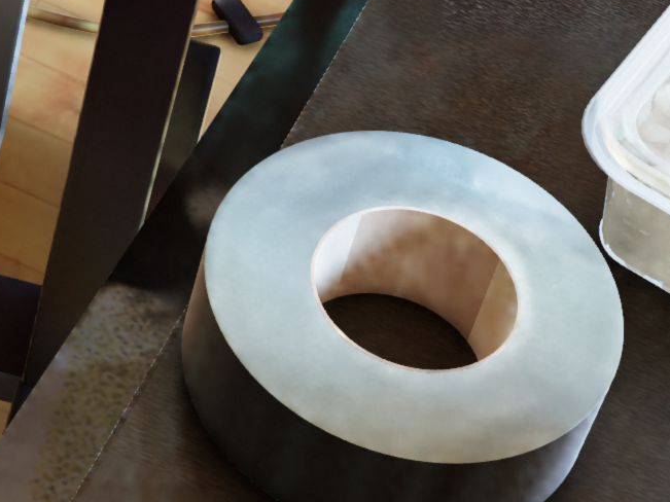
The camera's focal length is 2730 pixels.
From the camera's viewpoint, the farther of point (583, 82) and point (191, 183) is point (191, 183).
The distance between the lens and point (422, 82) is 112.0 cm.
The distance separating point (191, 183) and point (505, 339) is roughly 49.6 cm.
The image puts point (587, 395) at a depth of 96.2 cm.
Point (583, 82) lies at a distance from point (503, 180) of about 13.2 cm.
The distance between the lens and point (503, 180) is 102.3 cm.
